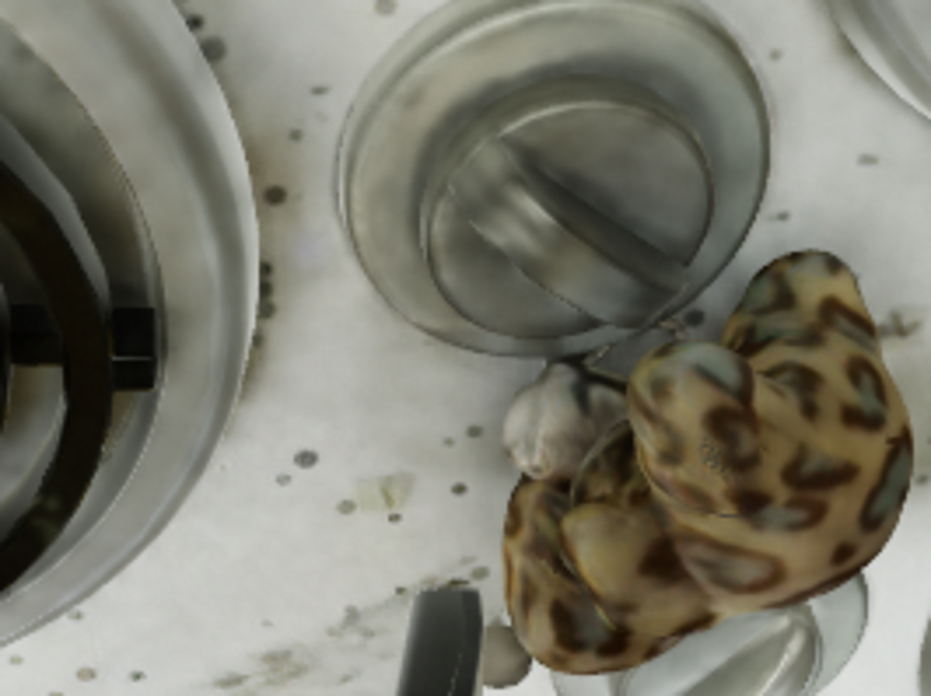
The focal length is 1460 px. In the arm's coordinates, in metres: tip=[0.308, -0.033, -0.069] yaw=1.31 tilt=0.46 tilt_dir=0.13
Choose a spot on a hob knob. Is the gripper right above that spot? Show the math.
Hob knob: at (603, 236)
Where the gripper would land: (758, 594)
Error right in the picture ≈ -0.014 m
Error up in the picture ≈ 0.038 m
Picture right, in the arm's axes = (cos(yaw), sin(yaw)) = (cos(1.31), sin(1.31)) = (0.258, 0.966)
Picture up, in the arm's axes = (-sin(yaw), cos(yaw)) = (-0.966, 0.258)
Move = error right · picture right + error up · picture up = -0.014 · (0.258, 0.966) + 0.038 · (-0.966, 0.258) = (-0.040, -0.004) m
Target = tip + move = (0.308, -0.033) + (-0.040, -0.004) = (0.268, -0.037) m
Distance to move = √((-0.040)² + (-0.004)²) = 0.040 m
Lined up (within 0.02 m)? 0.040 ≥ 0.02, so no
